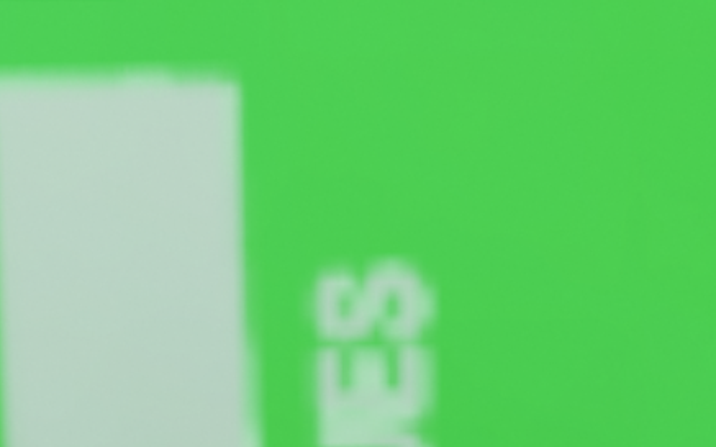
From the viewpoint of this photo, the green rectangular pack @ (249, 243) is 9.5 cm away.
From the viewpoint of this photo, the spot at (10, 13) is 9.2 cm away.
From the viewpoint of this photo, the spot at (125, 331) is 9.6 cm away.
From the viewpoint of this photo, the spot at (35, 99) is 9.3 cm away.
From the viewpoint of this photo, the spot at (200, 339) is 9.6 cm away.
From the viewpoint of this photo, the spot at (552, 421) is 9.6 cm away.
